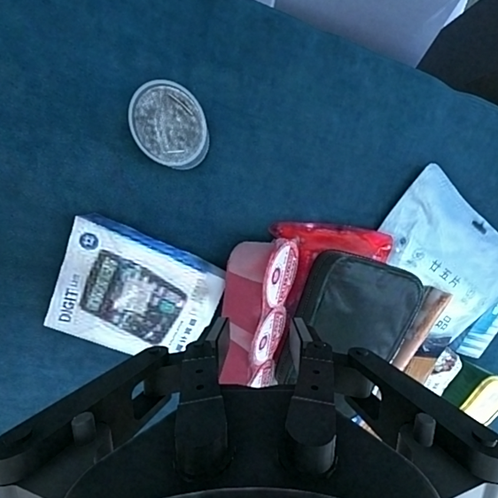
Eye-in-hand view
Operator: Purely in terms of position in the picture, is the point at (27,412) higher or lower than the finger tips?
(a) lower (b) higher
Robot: a
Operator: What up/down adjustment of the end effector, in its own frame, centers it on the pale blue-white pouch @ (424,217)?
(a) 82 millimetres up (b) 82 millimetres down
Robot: a
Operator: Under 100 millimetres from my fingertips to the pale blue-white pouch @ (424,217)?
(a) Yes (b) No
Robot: b
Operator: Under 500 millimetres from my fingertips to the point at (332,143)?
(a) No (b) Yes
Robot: b
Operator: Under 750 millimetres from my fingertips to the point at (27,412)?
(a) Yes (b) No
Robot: a
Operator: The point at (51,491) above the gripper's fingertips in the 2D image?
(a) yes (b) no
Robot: b
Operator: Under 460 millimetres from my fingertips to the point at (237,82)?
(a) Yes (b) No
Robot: a
